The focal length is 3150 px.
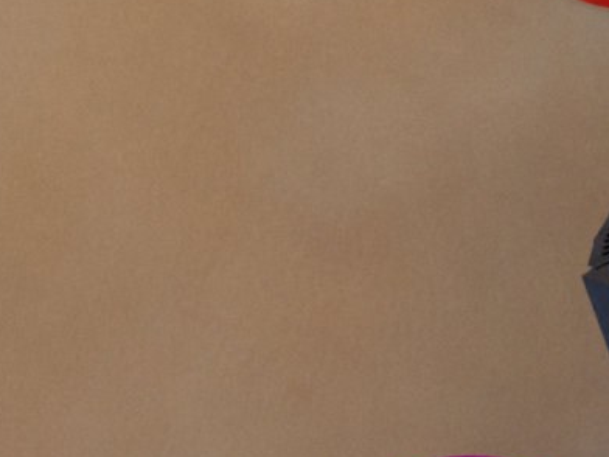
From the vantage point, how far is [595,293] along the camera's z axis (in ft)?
2.616

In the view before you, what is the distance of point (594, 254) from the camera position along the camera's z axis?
81.4cm

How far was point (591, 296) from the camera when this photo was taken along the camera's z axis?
802mm

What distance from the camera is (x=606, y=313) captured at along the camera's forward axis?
31.35 inches

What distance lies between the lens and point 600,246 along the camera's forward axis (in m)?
0.818
